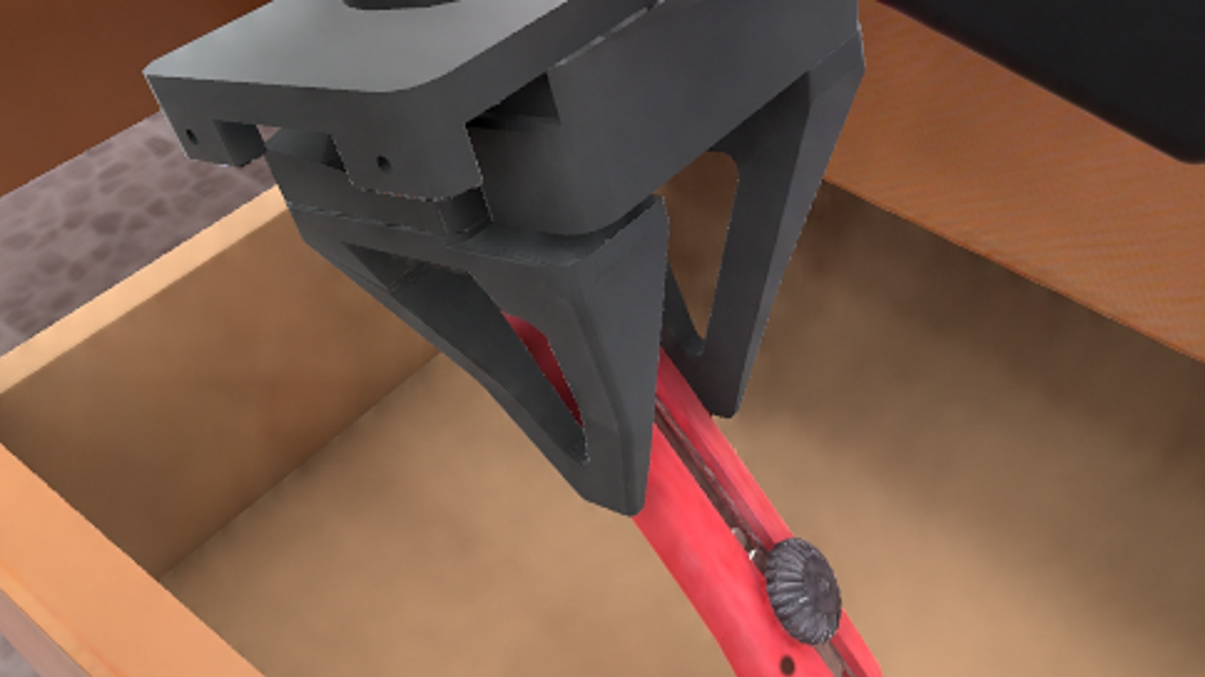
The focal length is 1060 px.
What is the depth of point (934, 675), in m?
0.291
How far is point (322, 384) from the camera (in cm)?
31.5
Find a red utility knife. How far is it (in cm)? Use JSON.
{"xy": [758, 598], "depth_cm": 21.3}
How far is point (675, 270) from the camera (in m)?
0.387
